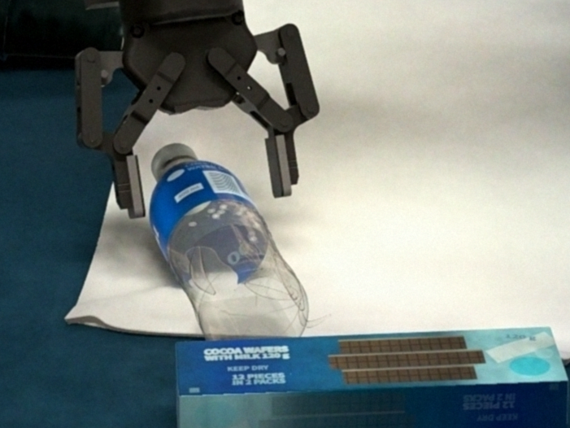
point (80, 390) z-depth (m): 1.16
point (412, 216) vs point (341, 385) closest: point (341, 385)
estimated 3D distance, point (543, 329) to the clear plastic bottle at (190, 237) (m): 0.22
